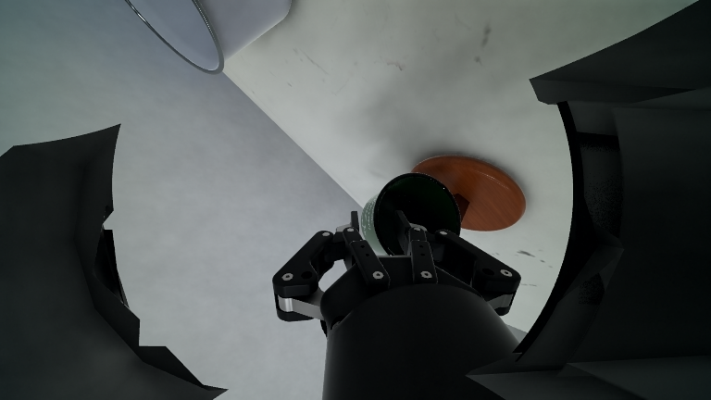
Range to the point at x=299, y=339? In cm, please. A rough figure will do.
62 centimetres
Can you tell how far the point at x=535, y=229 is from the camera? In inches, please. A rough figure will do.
11 inches
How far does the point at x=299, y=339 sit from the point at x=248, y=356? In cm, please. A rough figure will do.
13 centimetres
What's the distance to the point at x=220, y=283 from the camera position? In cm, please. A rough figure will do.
51 centimetres
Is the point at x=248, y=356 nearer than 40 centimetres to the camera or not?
No
